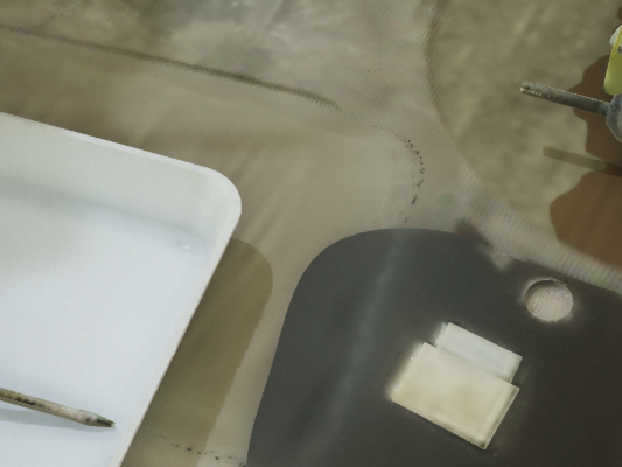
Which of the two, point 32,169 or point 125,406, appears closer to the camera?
point 125,406

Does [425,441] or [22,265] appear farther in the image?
[22,265]

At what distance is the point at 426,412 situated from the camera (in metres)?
0.477

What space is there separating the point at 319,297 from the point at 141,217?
8.1 centimetres

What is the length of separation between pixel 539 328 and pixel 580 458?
0.055m

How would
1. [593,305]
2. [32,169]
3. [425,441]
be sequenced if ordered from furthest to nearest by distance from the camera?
[32,169] → [593,305] → [425,441]

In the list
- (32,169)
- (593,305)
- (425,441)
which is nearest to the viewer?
(425,441)

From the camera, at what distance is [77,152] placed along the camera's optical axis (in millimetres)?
524

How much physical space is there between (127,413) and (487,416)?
130 millimetres

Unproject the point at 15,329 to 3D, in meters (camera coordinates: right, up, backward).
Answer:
(-0.113, -0.037, -0.503)

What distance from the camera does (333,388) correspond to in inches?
19.08

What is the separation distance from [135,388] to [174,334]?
0.035 m

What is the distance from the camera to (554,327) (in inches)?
19.60

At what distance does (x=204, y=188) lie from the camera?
1.680ft

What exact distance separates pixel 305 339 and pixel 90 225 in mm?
103

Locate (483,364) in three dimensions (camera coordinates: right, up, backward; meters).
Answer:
(0.064, -0.049, -0.489)

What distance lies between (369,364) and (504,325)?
0.178ft

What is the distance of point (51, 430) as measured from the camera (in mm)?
477

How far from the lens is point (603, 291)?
19.95 inches

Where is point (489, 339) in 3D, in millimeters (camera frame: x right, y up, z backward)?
(67, -40, -495)

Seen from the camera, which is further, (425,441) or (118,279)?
(118,279)

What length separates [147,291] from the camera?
51.2 cm

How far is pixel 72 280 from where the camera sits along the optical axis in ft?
1.694
